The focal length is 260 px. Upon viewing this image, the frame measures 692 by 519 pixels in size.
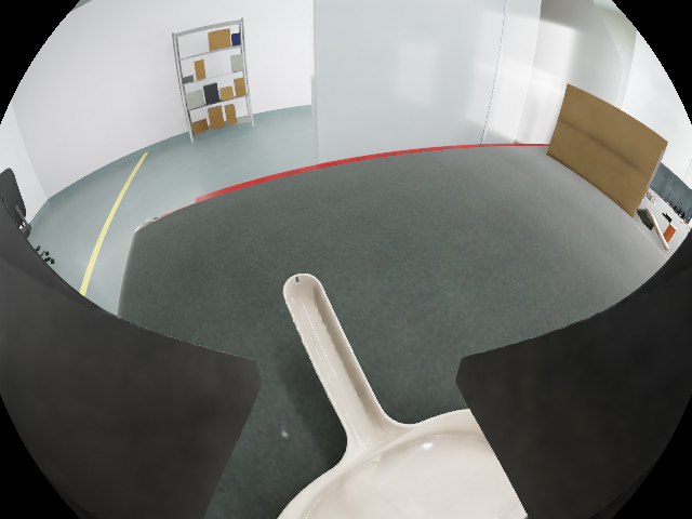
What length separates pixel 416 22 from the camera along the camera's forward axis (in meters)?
0.422

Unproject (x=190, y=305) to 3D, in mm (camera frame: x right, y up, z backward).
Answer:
(-192, -57, -274)

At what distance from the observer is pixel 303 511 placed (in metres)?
0.129

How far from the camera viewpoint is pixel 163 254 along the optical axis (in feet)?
1.113

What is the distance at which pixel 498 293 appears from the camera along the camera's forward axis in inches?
11.57

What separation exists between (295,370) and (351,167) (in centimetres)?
43.8

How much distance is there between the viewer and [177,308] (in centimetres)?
27.0

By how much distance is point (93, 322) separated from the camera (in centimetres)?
2.1

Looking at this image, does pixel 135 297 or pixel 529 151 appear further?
pixel 529 151

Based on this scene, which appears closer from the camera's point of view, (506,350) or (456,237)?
(506,350)

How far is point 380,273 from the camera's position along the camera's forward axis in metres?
0.318

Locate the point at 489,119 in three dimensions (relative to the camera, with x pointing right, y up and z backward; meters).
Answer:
(0.532, 0.519, -0.747)

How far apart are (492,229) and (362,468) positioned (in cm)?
39.9

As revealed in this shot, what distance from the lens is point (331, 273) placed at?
31.7cm

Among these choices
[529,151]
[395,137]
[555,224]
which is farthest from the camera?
[529,151]

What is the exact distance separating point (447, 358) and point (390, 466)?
12.2 centimetres

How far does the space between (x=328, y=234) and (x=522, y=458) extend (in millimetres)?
349

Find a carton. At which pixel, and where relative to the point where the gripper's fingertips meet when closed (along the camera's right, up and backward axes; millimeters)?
[583, 122], offset (907, 566, -493)
